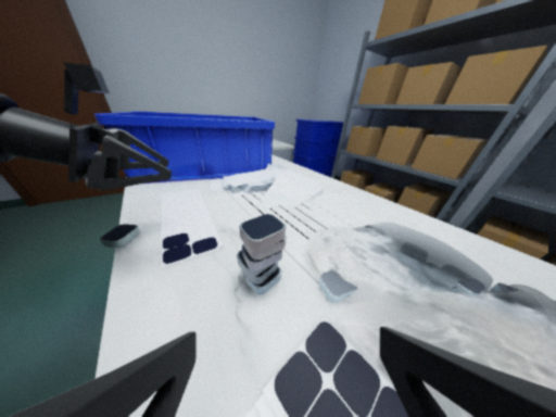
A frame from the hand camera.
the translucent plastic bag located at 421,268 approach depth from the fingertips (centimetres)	22.6
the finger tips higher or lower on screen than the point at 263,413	higher
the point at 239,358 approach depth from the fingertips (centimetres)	13.0
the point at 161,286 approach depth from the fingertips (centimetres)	20.5
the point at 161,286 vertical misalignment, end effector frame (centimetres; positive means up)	-7.2
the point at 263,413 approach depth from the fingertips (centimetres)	9.3
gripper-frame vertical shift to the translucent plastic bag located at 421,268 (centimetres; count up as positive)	-4.9
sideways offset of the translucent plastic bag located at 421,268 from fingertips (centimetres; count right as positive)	+26.3
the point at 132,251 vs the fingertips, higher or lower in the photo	higher
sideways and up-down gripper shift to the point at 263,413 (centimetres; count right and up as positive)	(-1.9, -14.9)
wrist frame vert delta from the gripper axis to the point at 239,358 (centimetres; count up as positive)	-12.7
